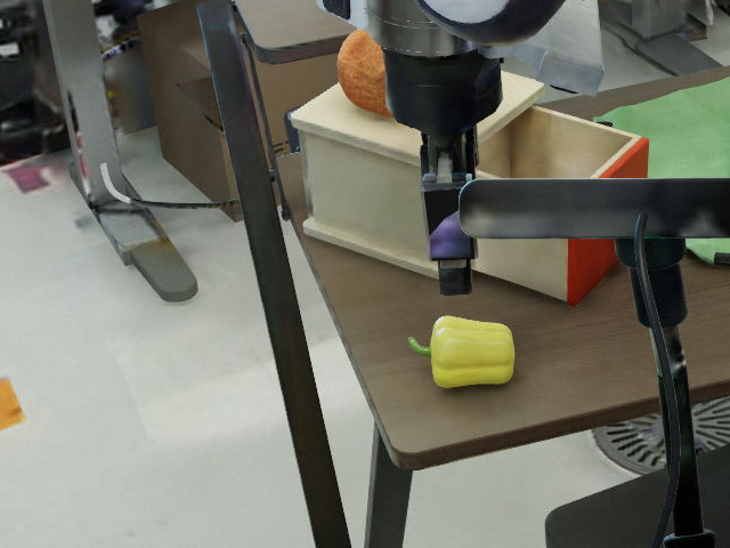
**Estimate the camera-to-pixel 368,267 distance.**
4.3 feet.

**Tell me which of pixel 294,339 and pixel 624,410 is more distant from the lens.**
Pixel 294,339.

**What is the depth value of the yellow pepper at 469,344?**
3.8 feet.

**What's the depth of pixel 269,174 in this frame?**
4.8 feet.

